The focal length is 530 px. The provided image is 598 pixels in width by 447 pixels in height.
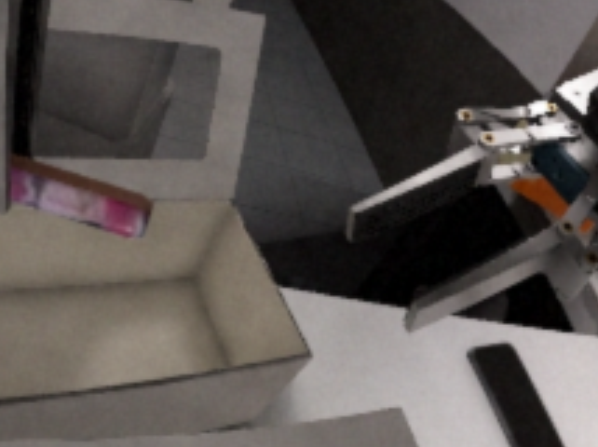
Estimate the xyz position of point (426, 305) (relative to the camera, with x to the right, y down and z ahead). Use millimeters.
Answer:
(51, 32, 205)

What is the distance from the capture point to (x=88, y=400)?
21.1 cm

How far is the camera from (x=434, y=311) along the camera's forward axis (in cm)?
21.3

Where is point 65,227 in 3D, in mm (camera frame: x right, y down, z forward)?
(-138, 3, 293)

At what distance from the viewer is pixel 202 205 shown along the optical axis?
13.12 inches

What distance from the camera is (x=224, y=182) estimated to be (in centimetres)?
34.0

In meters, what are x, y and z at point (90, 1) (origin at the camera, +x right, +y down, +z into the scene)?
(-0.104, -0.117, 0.243)

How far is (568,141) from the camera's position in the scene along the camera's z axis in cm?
25.9

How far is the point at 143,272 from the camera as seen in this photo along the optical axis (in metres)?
0.36

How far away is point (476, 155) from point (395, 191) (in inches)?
1.99

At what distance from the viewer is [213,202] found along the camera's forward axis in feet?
1.12

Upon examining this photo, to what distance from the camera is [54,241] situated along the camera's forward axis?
11.68 inches

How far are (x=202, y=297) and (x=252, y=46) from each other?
18.4 cm

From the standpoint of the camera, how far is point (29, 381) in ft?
0.90

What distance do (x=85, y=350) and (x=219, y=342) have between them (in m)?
0.10

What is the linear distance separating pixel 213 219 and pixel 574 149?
23.0 cm
